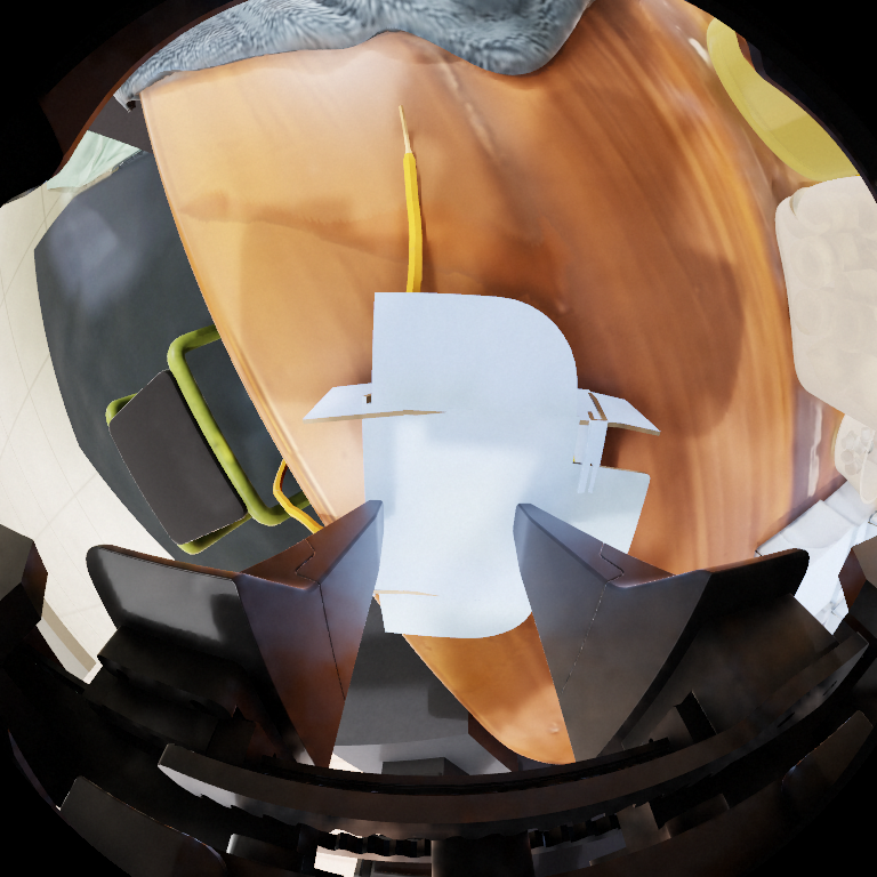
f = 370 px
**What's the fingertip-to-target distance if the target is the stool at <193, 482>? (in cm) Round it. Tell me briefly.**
The gap is 43 centimeters.

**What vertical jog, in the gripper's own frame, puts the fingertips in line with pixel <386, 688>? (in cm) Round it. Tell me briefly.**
Go 25 centimeters down.

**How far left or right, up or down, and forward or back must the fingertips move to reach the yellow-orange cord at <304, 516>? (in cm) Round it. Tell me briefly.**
Roughly 6 centimeters left, 2 centimeters down and 4 centimeters forward.

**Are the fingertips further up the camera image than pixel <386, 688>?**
Yes.

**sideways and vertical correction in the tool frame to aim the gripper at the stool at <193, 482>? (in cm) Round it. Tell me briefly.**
It's 31 centimeters left and 12 centimeters down.

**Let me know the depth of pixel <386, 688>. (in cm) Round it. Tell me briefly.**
I'd estimate 29 centimeters.

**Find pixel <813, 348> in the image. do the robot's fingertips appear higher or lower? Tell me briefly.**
The robot's fingertips are lower in the image.

